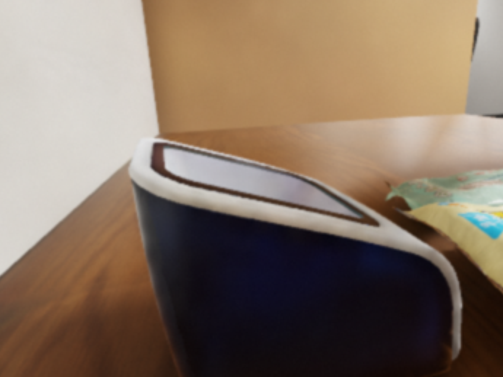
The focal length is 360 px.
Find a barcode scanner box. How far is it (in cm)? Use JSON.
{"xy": [226, 233], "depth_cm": 9.6}
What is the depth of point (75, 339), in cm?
17.0
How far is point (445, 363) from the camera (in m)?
0.13
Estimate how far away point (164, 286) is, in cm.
9.9
